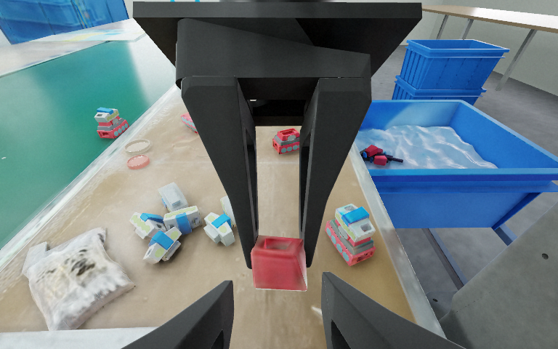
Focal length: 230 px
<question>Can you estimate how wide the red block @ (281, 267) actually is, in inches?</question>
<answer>0.9</answer>
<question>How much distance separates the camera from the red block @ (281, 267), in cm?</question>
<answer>8.9</answer>
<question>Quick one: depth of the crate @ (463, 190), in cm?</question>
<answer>54.3</answer>
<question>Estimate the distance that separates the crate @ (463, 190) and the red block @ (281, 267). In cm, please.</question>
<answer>63.3</answer>
